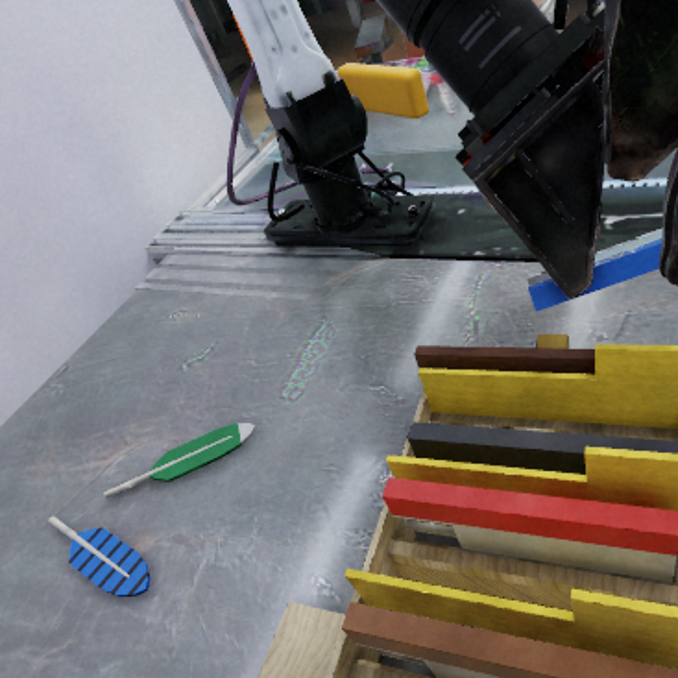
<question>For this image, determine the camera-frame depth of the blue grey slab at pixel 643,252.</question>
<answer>26.1 centimetres</answer>
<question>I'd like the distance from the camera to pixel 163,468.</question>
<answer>47.3 centimetres</answer>
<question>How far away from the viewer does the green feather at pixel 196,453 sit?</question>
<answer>47.3 centimetres</answer>
